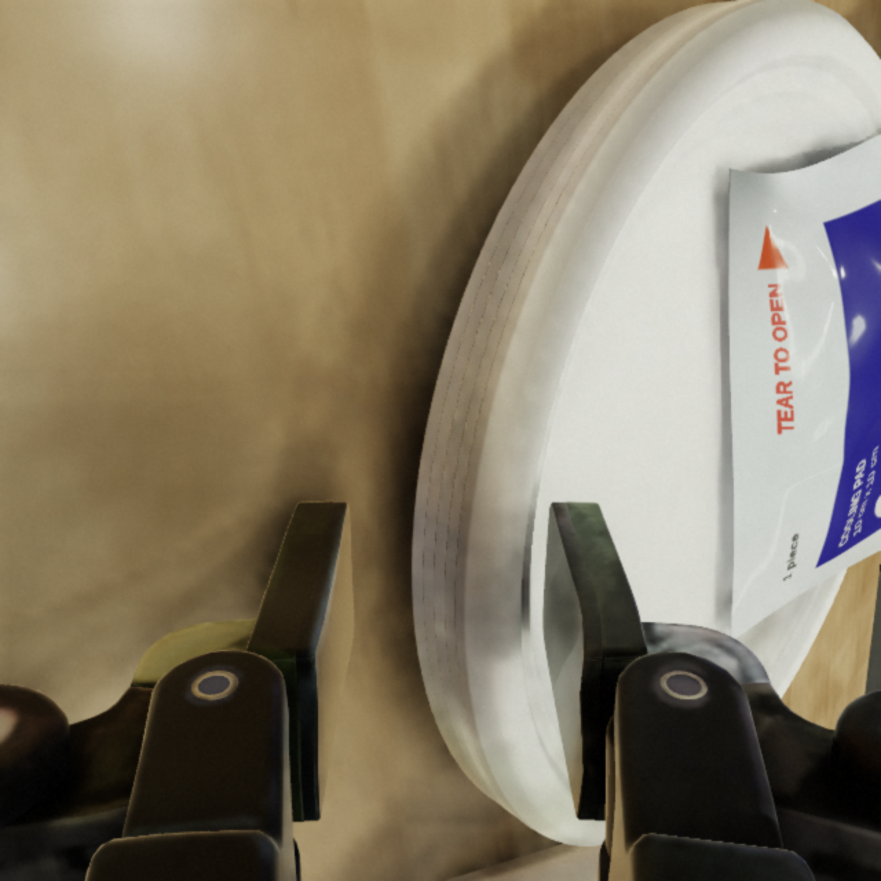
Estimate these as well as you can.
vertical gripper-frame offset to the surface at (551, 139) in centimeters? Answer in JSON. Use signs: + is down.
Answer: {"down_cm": -5.6}
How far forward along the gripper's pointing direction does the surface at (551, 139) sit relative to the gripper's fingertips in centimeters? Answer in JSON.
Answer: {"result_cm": 1.5}
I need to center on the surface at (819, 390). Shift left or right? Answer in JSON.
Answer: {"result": "right"}
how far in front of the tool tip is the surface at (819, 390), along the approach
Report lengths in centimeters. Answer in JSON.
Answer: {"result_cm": 5.8}
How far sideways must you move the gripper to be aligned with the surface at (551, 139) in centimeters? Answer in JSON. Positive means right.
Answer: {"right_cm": 1.4}
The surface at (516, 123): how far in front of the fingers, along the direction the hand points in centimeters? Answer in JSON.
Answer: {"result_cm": 3.3}
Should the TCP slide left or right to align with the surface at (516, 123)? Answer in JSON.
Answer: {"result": "right"}
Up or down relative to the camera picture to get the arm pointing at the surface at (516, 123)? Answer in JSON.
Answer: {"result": "up"}
